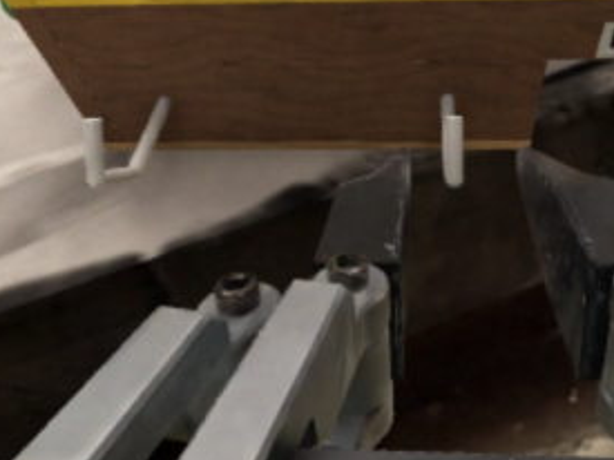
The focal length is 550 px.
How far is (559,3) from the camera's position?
12.4cm

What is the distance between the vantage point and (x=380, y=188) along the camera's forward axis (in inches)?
3.78

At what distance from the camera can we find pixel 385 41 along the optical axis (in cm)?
14.4

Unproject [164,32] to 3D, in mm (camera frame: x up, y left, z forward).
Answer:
(56, 38, 154)

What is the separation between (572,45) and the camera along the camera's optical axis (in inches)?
5.29

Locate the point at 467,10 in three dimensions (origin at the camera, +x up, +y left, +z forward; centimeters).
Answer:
(5.7, -4.2, 13.1)

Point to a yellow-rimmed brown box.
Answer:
[487, 65]

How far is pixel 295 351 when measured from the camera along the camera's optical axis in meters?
0.052

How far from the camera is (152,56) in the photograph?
16.2 centimetres

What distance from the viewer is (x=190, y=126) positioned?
0.187 meters

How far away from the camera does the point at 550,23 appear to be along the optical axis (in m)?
0.130

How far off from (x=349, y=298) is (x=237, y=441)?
20mm
